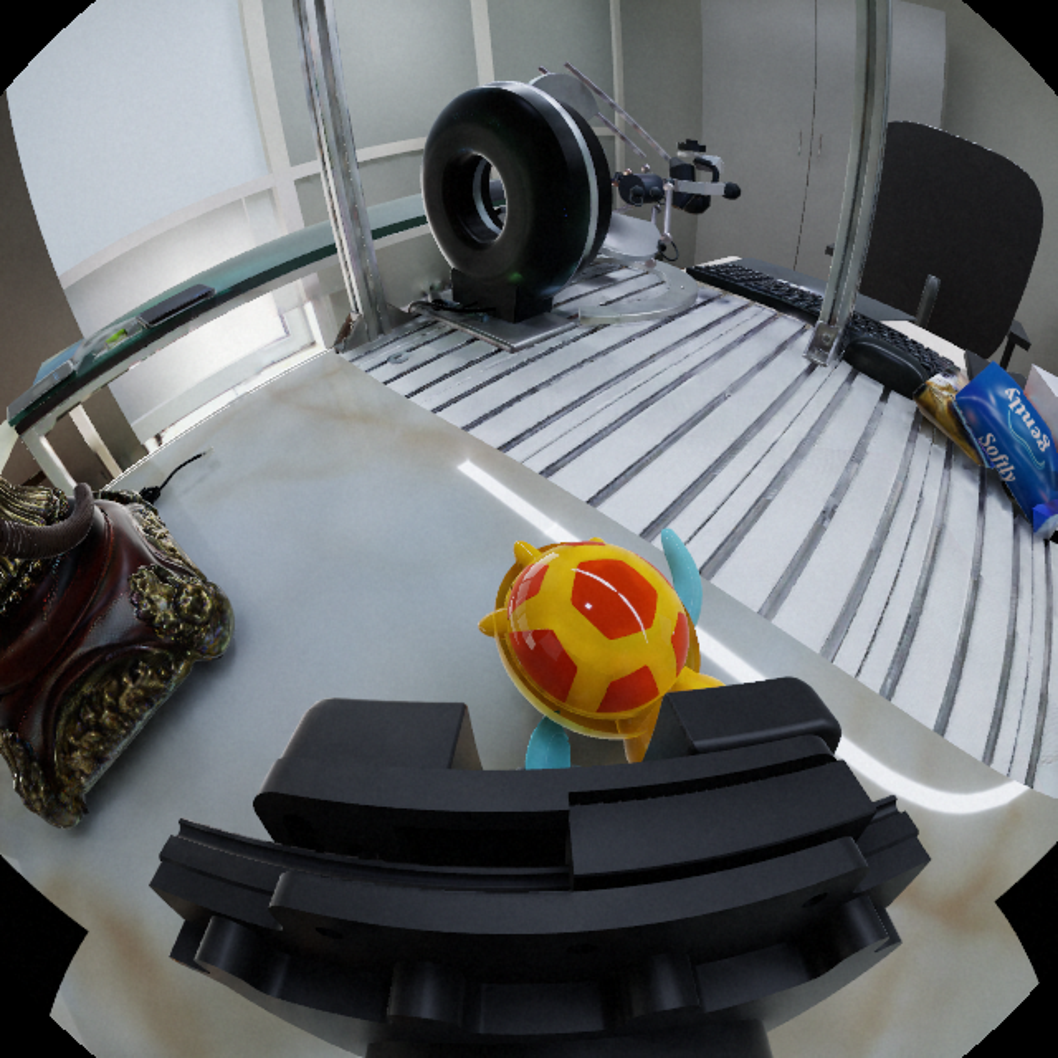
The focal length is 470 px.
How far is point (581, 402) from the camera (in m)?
0.37
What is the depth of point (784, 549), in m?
0.24
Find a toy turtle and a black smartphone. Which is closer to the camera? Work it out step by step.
Toy turtle: pixel (577, 640), depth ≈ 13.3 cm
Black smartphone: pixel (204, 291), depth ≈ 81.2 cm
Compare the depths: 13.3 < 81.2
Closer: toy turtle
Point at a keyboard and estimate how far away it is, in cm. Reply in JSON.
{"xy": [799, 303], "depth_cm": 46.2}
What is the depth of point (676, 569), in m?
0.18
